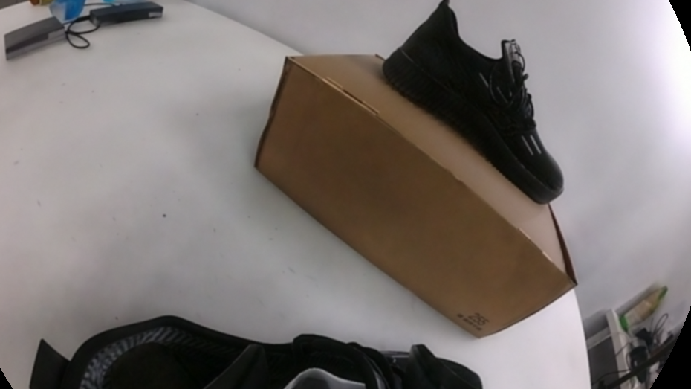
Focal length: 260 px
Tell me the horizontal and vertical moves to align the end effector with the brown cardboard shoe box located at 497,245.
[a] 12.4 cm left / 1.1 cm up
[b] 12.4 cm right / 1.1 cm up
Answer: b
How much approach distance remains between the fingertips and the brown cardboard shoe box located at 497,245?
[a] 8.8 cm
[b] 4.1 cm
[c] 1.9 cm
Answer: a
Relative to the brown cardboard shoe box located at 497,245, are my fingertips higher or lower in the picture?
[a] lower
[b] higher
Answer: a
